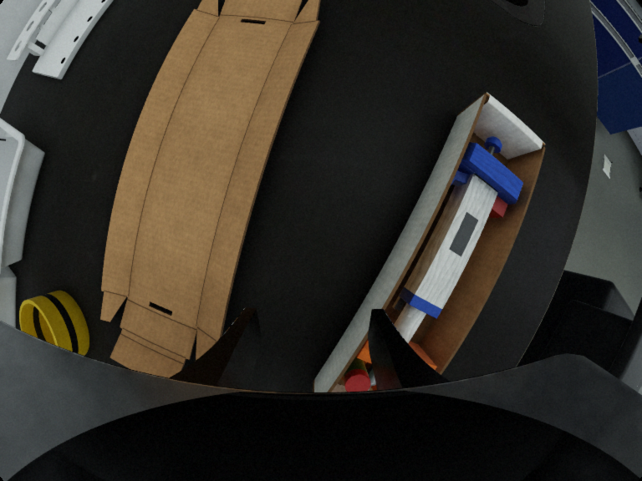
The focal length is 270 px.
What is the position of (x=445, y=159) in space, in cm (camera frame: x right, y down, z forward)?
(9.4, -6.0, 18.5)

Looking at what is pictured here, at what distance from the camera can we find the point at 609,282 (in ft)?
1.023

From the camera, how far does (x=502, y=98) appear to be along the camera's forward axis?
0.206 meters

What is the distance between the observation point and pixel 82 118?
197mm

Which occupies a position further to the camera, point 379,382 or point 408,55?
point 408,55

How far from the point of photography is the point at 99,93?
19.6 cm

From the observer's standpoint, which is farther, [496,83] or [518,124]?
[496,83]

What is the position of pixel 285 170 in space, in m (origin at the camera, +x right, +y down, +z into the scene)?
(-0.028, -0.054, 0.207)

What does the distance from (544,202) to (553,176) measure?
0.034 metres

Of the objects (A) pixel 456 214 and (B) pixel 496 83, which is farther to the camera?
(B) pixel 496 83

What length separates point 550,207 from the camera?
8.42 inches

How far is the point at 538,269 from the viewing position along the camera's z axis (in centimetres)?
21.8

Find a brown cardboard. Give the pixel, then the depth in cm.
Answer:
(182, 242), 20.5 cm

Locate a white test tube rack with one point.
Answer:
[64, 63]

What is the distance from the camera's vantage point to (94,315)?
21.1 centimetres

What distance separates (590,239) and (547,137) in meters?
1.724

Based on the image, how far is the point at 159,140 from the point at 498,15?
0.396 m

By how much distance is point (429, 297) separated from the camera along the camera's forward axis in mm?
178

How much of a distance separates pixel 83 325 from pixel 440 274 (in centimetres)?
34.4
